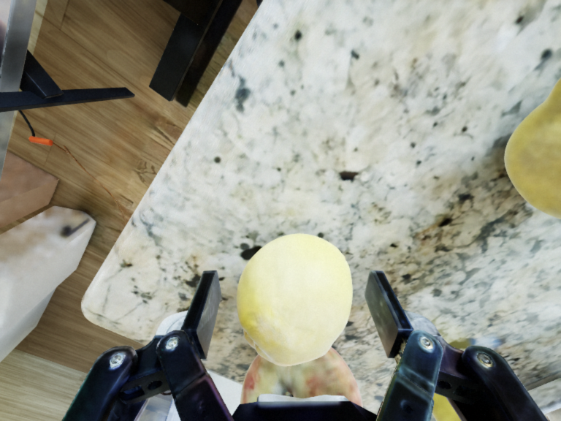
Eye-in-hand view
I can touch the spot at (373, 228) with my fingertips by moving 50 mm to the right, 23 mm up and 9 mm forward.
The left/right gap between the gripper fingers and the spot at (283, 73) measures 6 mm to the left.
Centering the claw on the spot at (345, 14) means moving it 19 mm to the right and 127 mm up.
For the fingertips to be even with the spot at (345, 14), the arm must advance 9 mm.
